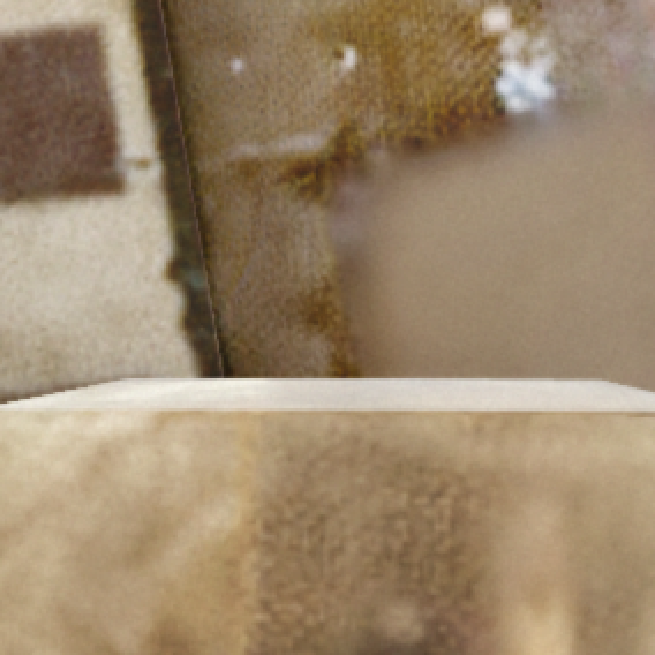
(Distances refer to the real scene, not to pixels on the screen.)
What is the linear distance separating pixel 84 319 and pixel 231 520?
0.448 ft

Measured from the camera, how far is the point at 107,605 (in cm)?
10.0

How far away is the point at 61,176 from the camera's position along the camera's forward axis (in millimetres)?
226

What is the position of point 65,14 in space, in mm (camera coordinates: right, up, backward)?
(-64, 77, -226)

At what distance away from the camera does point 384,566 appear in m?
0.099

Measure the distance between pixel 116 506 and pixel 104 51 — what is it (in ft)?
0.508

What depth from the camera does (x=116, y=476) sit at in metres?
0.100

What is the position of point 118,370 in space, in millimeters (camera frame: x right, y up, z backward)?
(-50, -10, -225)

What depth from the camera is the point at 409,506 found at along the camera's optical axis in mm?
99

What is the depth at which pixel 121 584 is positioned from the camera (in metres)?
0.100

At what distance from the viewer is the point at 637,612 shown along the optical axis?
9.7 cm

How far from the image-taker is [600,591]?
3.84 inches

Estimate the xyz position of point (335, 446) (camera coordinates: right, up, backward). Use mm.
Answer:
(1, -12, -99)

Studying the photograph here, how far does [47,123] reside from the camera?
0.226m
